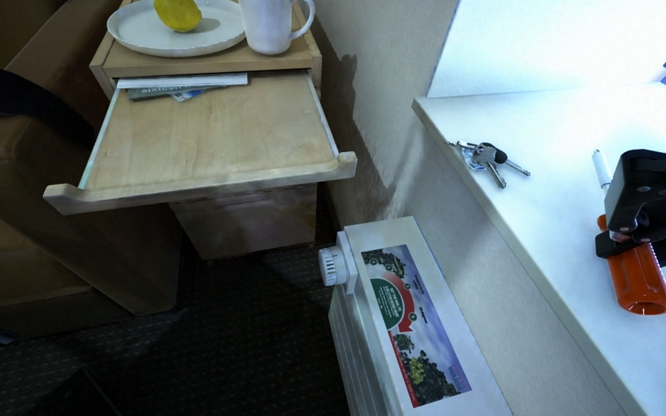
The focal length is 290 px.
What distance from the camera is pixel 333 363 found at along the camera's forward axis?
0.87 m

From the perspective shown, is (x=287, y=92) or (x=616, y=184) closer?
(x=616, y=184)

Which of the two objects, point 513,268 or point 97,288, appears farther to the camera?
point 97,288

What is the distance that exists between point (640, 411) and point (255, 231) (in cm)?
85.1

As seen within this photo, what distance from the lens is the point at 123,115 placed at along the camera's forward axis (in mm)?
463

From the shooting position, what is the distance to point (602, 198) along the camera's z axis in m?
0.31

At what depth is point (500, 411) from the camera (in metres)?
0.33

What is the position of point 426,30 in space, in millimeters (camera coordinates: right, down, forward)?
(124, -236, 384)

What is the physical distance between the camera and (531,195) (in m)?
0.30

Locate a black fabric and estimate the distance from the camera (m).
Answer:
[23,91], 0.446 m

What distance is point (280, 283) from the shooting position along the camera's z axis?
3.353 feet

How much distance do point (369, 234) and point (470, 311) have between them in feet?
0.57

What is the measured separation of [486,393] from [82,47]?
936 millimetres

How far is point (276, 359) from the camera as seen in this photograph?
0.87 metres

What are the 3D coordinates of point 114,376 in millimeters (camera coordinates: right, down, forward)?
(-620, 480, 822)

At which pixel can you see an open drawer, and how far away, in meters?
(148, 136), 0.437 meters

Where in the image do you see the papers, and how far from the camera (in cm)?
[123, 80], 50.2 cm

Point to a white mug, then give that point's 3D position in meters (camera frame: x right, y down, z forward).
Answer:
(261, 36), at (-0.125, -0.301, 0.507)

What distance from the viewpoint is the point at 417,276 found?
42.0 centimetres

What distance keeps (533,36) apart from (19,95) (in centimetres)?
74.4

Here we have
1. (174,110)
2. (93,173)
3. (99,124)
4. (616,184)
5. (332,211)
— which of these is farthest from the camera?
(332,211)

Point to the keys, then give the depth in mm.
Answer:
(471, 158), 323 mm
